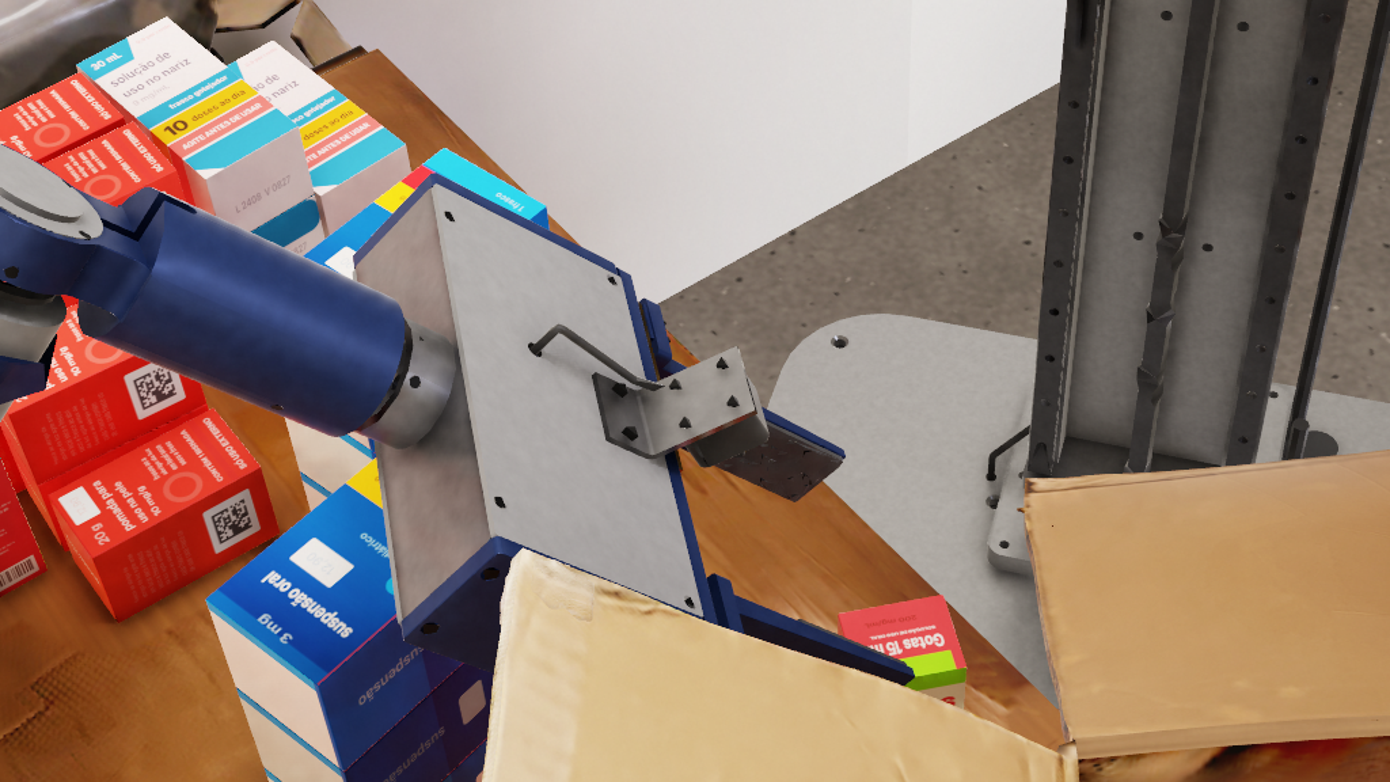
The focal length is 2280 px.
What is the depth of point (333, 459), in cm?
89.4
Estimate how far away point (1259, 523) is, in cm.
64.1
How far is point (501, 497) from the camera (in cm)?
62.1
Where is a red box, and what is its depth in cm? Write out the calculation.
Pixel: (130, 564)
Endpoints: (76, 563), (257, 462)
Apparent span = √((257 - 76)² + (563 - 462)²) = 207 px
True span ≈ 8.6 cm
Depth = focal length · true span / apparent span = 2280 · 8.6 / 207 = 94.7 cm
